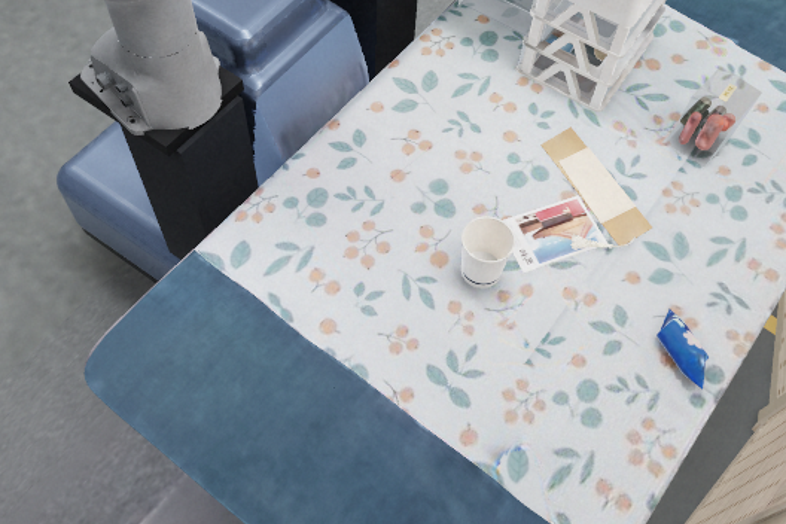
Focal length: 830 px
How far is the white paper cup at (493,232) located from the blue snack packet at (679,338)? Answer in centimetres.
29
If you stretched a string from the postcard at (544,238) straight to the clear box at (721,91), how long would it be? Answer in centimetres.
35
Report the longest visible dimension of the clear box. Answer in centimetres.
14
